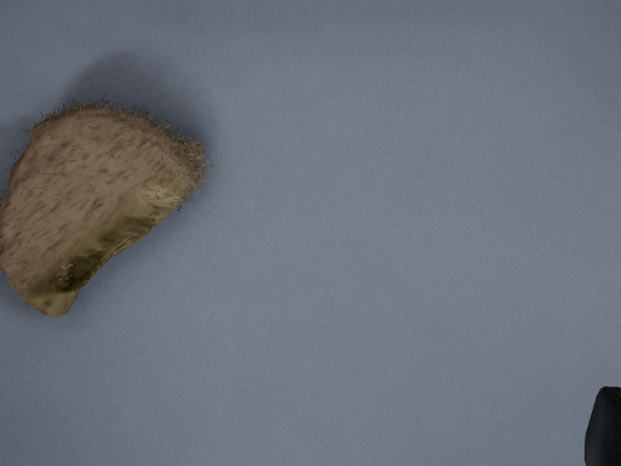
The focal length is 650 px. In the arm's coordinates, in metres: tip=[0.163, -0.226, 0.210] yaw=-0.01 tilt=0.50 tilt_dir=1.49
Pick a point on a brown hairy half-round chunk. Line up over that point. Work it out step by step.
Brown hairy half-round chunk: at (73, 183)
Where the gripper would land: (265, 300)
Offset right in the image ≈ -0.074 m
Offset up in the image ≈ 0.050 m
Image right, in the arm's axes = (cos(yaw), sin(yaw)) = (cos(-0.01), sin(-0.01)) = (1.000, -0.010)
Image up, in the arm's axes = (-sin(yaw), cos(yaw)) = (0.010, 1.000)
Move = offset right × image right + offset up × image up = -0.074 × (1.000, -0.010) + 0.050 × (0.010, 1.000) = (-0.073, 0.051) m
Goal = tip + move = (0.163, -0.226) + (-0.073, 0.051) = (0.090, -0.175) m
Distance to move = √((-0.073)² + 0.051²) = 0.089 m
Lined up to begin with (within 0.02 m)? 0.089 ≥ 0.02, so no
